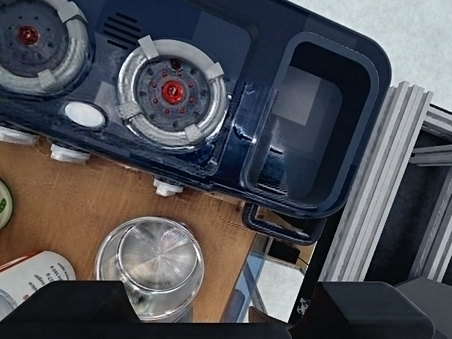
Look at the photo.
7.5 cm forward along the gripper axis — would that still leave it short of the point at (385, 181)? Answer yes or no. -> yes
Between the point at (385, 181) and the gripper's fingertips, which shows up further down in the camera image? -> In the camera image, the gripper's fingertips appear further down.
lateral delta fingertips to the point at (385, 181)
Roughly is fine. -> 19 cm to the right or so.
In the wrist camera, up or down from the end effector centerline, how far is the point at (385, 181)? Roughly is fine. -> Looks like 8 cm up.
